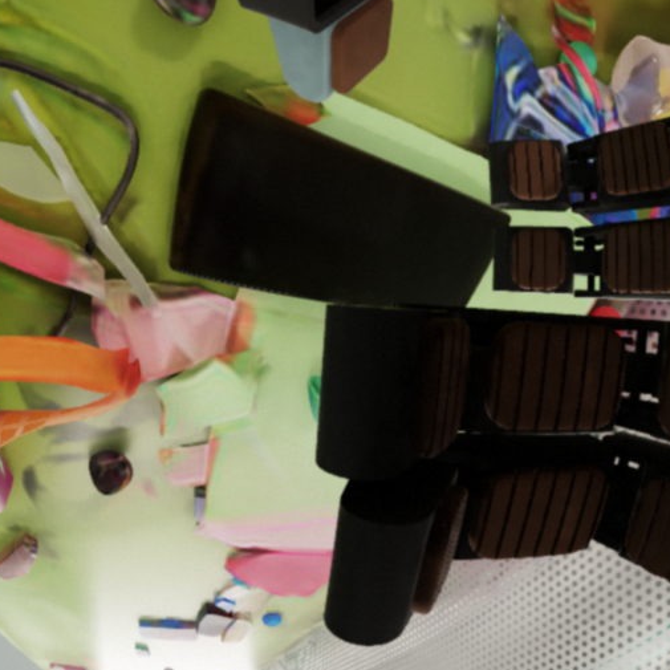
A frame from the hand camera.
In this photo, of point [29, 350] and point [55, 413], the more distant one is point [55, 413].
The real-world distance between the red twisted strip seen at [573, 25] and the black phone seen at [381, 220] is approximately 16 cm.
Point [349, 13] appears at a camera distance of 6 cm.
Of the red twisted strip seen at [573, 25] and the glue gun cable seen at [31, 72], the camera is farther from the red twisted strip.
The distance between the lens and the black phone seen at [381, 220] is 19 cm.
